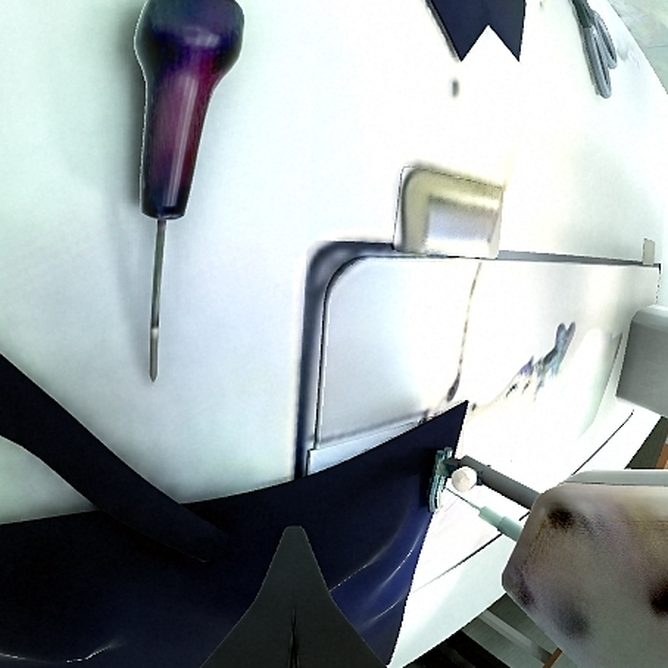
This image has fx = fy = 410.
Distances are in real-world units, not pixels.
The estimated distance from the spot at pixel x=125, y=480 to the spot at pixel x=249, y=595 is 0.056 m.
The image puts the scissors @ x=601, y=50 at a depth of 0.194 m.
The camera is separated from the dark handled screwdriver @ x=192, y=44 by 0.061 m.
